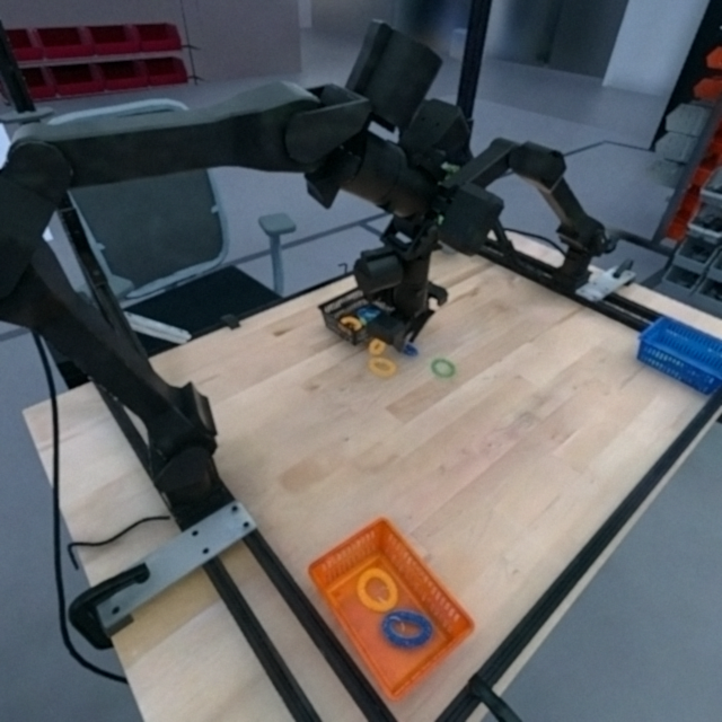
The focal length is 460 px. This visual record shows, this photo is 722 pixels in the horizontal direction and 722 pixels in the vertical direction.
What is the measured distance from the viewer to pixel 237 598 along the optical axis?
523 mm

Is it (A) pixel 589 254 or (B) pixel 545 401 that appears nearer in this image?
(B) pixel 545 401

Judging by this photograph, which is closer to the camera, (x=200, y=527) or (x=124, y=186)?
(x=200, y=527)

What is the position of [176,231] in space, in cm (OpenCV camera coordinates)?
(-63.6, -44.6, 159.0)

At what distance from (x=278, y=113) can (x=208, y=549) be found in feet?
1.588

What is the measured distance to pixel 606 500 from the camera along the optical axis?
2.145 ft

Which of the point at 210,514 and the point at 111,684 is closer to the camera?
the point at 210,514

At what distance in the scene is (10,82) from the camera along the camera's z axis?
53.1 centimetres

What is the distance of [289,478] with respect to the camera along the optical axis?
66.9 cm

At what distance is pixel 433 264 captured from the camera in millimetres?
1161

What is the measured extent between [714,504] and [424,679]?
1.643 m

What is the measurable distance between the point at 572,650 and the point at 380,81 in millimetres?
1463

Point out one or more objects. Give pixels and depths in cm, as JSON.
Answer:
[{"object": "blue basket", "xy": [654, 336], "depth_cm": 91.3}, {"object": "blue coiled ring", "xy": [411, 617], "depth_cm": 51.8}, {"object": "orange basket", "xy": [384, 662], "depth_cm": 49.2}]

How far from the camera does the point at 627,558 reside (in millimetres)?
1461

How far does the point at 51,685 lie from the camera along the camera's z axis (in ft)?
3.837

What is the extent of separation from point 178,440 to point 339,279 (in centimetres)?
67.6

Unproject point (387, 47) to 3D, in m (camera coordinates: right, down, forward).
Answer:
(0.021, -0.248, 0.365)

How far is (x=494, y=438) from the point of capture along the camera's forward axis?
2.413 feet
